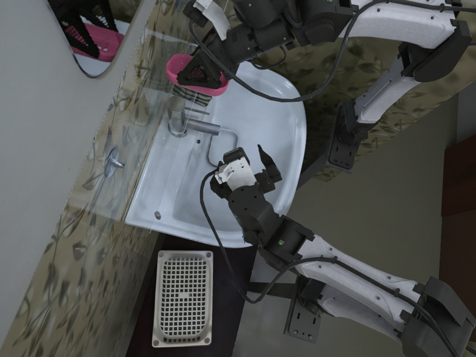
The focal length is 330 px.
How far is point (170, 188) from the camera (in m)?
0.846
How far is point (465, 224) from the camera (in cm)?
164.5
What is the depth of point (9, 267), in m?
0.359
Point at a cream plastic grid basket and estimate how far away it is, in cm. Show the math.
Location: (177, 292)
Edges: (181, 346), (183, 250)
Size in pixels = √((183 − 181)² + (346 − 250)²) = 96 px
Actual size ≈ 27.7 cm
Depth = focal length × actual size ÷ size in pixels = 330 × 27.7 ÷ 96 = 95.2 cm
